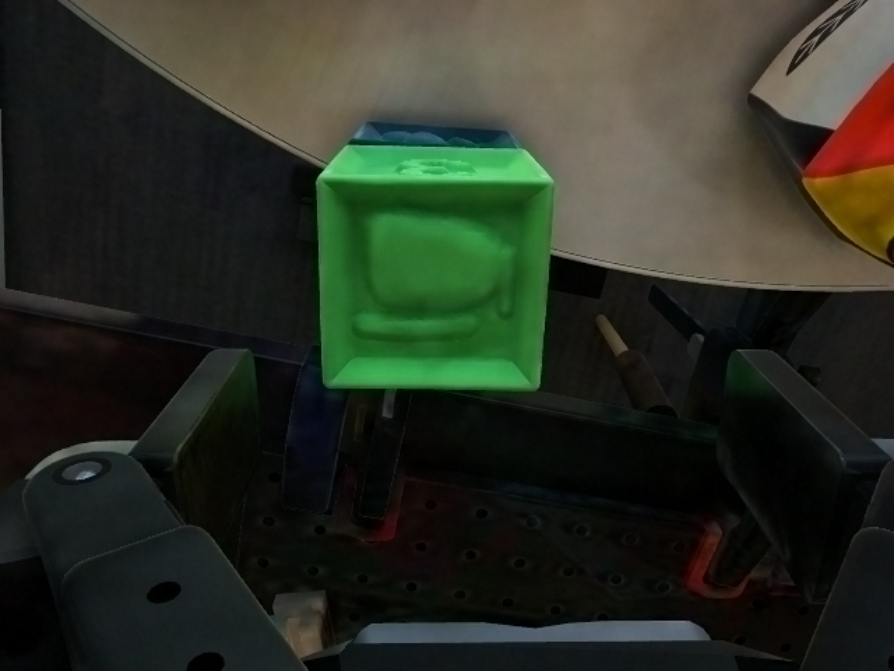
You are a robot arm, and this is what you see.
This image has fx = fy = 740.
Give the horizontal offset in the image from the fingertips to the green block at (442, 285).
About 8 mm to the left.
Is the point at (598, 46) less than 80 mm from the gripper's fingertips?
no
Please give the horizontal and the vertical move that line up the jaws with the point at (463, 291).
Move 3 mm to the left and 3 mm up to align with the point at (463, 291).
